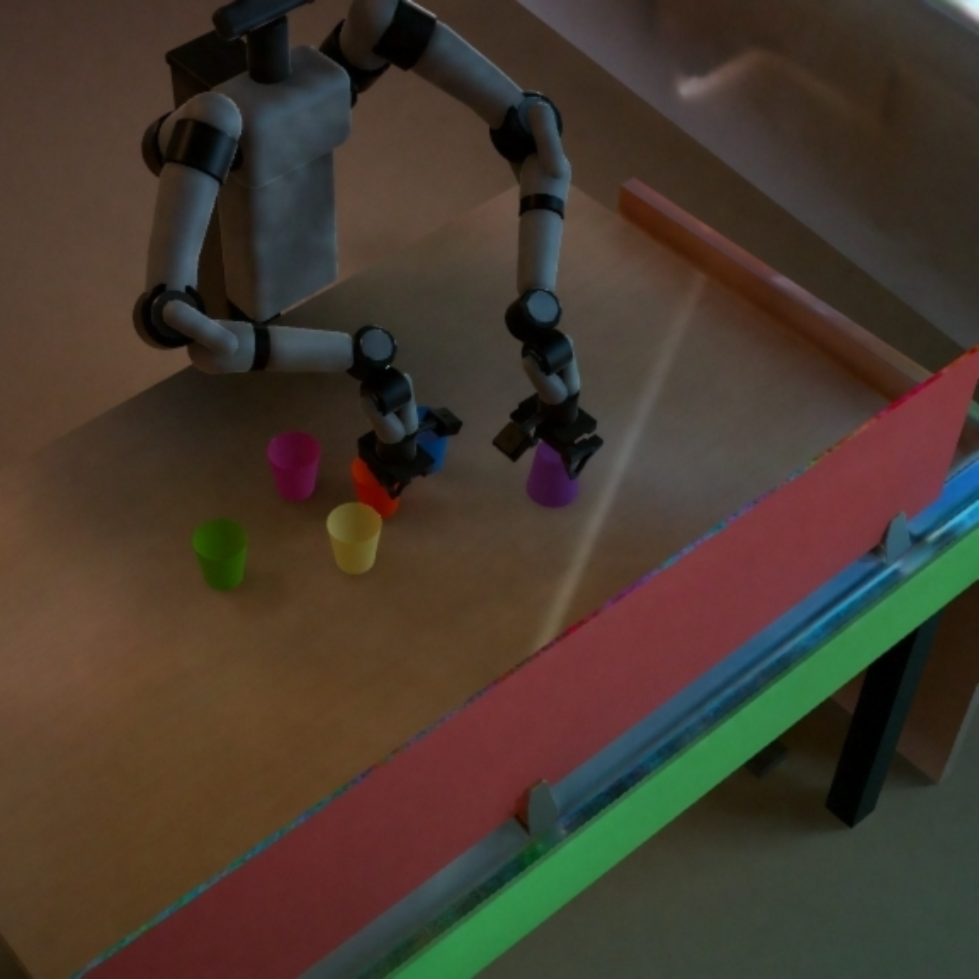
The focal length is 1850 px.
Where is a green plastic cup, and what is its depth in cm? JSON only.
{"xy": [230, 537], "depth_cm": 266.1}
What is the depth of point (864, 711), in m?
3.007
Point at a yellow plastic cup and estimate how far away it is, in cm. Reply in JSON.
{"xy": [345, 526], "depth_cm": 267.9}
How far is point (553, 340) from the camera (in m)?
2.572
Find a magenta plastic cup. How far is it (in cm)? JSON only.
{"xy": [294, 458], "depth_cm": 278.4}
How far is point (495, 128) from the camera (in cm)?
263.6
